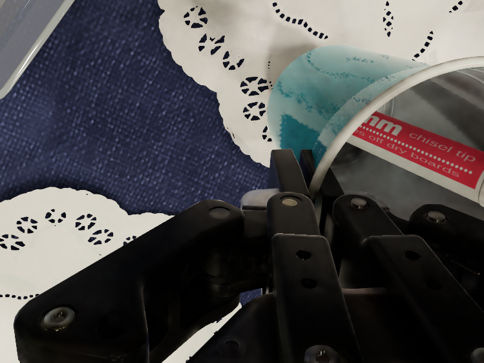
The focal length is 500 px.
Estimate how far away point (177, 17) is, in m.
0.27
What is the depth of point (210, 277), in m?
0.13
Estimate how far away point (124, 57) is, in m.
0.28
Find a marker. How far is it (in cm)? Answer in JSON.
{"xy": [437, 163], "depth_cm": 18.0}
